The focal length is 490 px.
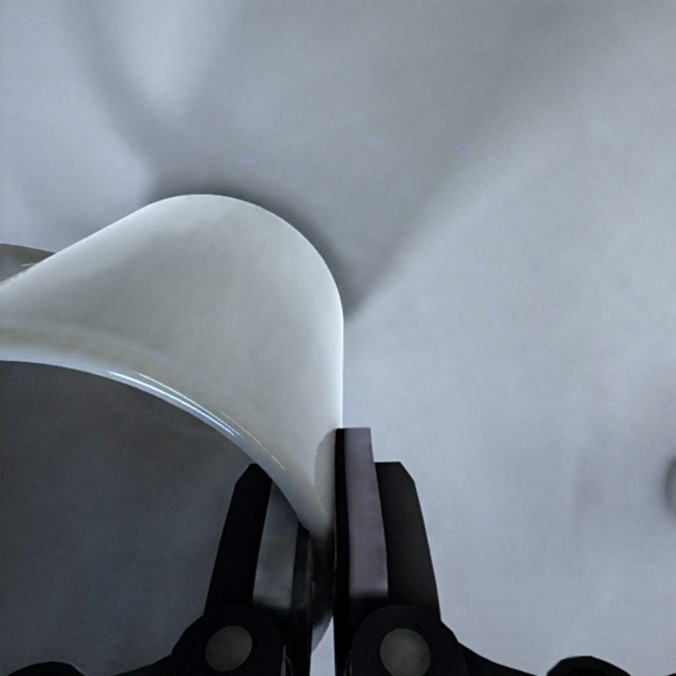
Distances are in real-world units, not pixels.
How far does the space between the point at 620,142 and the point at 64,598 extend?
198 mm

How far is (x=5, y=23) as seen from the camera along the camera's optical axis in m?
0.15

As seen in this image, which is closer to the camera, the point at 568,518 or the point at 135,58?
the point at 135,58

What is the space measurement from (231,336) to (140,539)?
80 millimetres

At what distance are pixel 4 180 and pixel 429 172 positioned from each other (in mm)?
144

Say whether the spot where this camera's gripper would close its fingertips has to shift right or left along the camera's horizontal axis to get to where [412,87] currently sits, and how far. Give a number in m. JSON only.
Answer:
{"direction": "right", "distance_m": 0.025}

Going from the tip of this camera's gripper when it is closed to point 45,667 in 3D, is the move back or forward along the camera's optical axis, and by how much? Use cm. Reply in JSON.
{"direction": "back", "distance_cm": 4.6}

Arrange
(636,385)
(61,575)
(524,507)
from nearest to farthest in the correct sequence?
1. (61,575)
2. (636,385)
3. (524,507)

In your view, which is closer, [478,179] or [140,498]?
[140,498]

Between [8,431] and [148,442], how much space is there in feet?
0.14

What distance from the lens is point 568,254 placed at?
0.17m

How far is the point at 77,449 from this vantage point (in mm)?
133

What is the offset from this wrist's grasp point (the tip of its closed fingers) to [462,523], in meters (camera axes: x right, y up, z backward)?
(0.061, -0.063, -0.133)

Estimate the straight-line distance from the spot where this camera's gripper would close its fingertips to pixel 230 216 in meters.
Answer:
0.07

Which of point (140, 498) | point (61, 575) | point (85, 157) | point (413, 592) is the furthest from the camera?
point (85, 157)

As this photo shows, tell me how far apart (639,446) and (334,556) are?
0.19 m

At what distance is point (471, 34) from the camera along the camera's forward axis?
0.475 ft

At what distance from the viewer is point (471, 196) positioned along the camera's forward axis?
0.17 metres

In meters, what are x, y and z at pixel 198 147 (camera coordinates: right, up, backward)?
(-0.046, 0.062, -0.160)

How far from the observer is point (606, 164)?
0.16 m

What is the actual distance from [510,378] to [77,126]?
179 mm

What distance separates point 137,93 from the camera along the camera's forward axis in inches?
6.05

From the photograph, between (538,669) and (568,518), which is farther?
(538,669)

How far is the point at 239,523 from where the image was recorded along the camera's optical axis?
75 mm

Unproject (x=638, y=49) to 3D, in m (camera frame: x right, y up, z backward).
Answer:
(0.089, 0.086, -0.146)

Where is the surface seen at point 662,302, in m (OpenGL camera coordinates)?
(0.119, 0.013, -0.180)

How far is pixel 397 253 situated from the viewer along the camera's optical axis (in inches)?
6.86
